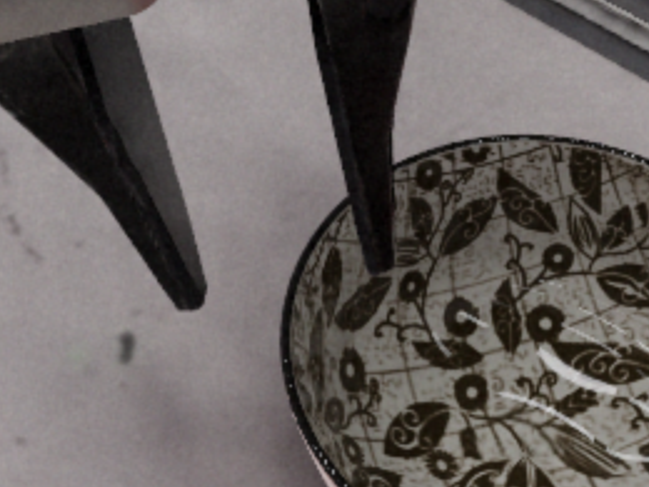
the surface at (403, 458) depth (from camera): 48.3 centimetres
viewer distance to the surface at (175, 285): 40.6 centimetres
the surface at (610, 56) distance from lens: 60.0 centimetres
